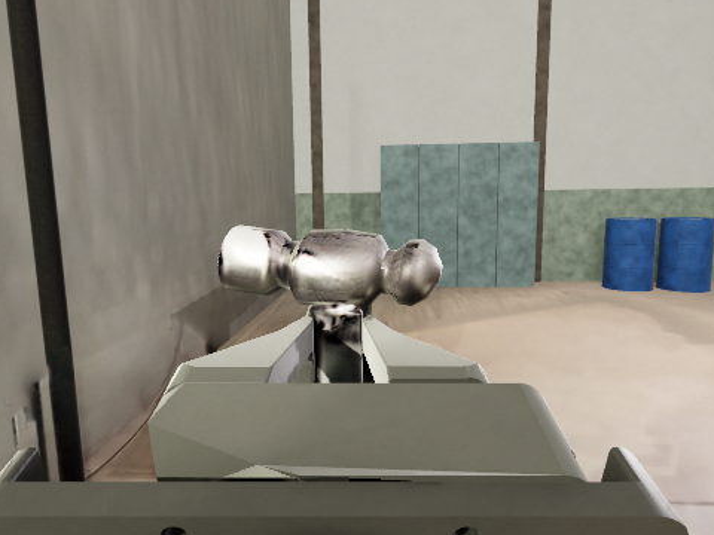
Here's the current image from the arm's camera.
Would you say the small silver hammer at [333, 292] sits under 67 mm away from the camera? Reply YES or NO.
NO.

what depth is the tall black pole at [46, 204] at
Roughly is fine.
131 cm.

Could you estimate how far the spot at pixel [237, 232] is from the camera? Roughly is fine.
16 cm.

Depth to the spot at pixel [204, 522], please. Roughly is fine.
7 cm.

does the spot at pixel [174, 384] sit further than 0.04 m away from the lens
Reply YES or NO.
YES.

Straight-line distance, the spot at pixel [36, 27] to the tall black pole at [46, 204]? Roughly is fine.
45 cm.

